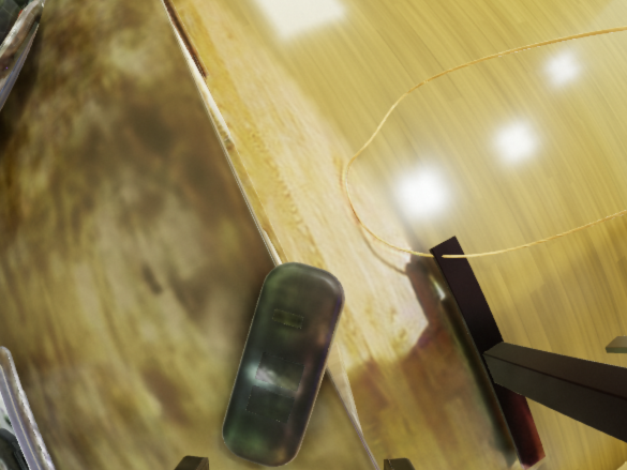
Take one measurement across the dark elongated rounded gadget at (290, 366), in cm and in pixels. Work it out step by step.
Actual size ≈ 3.6 cm
Edges: (242, 352), (323, 376)
Size in pixels = sqrt((323 - 242)^2 + (376 - 352)^2) = 84 px
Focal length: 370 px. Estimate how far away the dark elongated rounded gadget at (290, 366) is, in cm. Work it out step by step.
Depth = focal length * actual size / size in pixels = 370 * 3.6 / 84 = 15.9 cm
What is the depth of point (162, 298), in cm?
17.0
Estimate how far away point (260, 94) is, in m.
1.00
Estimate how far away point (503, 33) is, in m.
1.00
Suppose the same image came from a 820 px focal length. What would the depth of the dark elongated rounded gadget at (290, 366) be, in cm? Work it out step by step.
Depth = focal length * actual size / size in pixels = 820 * 3.6 / 84 = 35.1 cm
